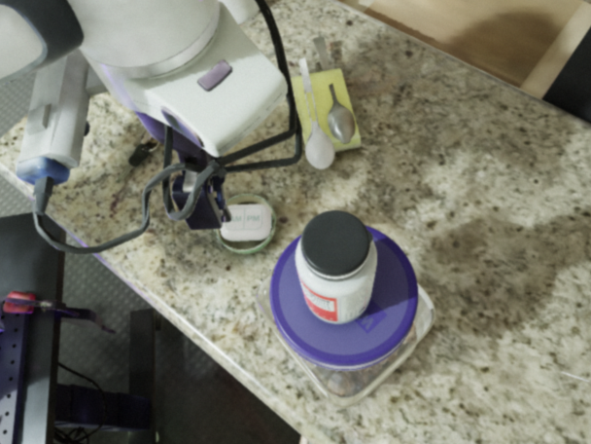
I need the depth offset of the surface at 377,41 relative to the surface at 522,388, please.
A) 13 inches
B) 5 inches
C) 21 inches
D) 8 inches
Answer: D)
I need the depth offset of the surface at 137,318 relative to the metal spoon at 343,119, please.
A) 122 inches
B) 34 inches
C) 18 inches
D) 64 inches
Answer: B)
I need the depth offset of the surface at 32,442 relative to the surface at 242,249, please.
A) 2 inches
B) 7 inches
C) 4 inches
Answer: B)
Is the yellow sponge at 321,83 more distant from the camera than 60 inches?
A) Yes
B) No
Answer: B)
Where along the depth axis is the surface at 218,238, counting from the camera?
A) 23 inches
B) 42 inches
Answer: A)
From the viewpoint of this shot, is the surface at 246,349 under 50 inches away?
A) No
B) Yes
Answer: B)
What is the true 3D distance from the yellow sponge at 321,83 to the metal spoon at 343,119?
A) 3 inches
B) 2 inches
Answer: A)
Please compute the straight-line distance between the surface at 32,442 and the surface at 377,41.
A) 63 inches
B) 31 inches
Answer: B)
